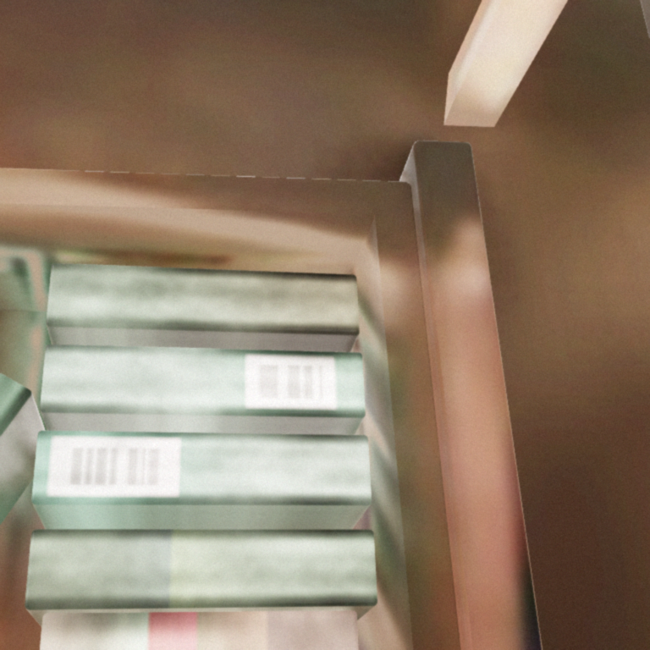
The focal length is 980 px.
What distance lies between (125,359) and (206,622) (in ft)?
0.244

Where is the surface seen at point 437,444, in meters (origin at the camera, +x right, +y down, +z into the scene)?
(0.030, 0.032, 0.258)

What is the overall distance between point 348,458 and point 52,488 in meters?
0.079

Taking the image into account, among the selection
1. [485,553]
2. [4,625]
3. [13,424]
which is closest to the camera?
[485,553]

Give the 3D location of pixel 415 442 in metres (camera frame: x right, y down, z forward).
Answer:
(0.024, 0.031, 0.257)

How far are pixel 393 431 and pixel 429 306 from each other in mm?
37

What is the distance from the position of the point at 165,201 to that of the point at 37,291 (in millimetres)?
67

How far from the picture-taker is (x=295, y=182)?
0.286 metres

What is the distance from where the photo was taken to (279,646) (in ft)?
0.808

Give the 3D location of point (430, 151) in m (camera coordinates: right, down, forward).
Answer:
(0.031, -0.051, 0.288)

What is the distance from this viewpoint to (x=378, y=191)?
0.289 m

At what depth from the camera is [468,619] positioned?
0.764 ft

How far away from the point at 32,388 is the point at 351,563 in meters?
0.127

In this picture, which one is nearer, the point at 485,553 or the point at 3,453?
the point at 485,553

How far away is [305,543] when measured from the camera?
25.6 cm

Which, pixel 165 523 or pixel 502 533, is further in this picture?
pixel 165 523

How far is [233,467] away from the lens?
0.262 metres

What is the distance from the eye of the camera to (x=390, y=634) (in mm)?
258

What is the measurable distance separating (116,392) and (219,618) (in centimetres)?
6.6

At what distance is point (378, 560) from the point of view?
27.4 cm

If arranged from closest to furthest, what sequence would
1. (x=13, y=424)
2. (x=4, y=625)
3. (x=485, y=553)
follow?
(x=485, y=553), (x=13, y=424), (x=4, y=625)

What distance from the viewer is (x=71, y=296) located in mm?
276

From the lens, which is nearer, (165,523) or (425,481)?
(425,481)
